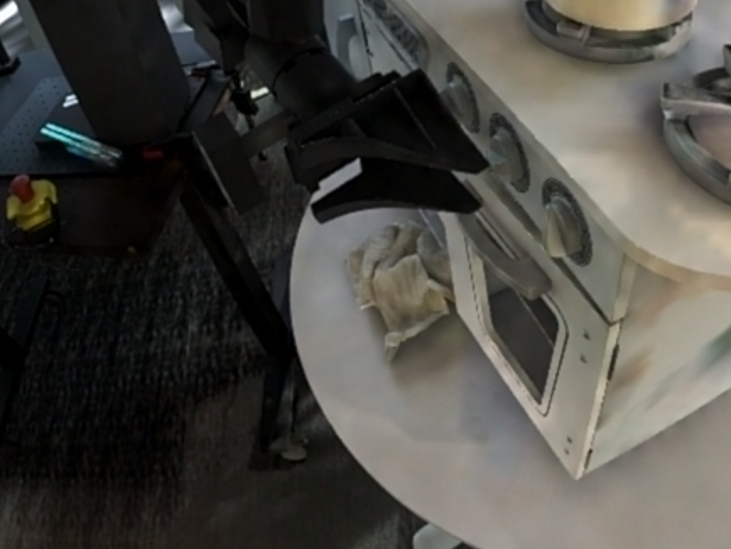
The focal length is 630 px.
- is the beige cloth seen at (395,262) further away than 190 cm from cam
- nope
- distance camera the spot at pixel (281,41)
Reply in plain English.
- Around 43.4 cm.
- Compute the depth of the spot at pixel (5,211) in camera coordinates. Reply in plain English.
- Maybe 100.2 cm.
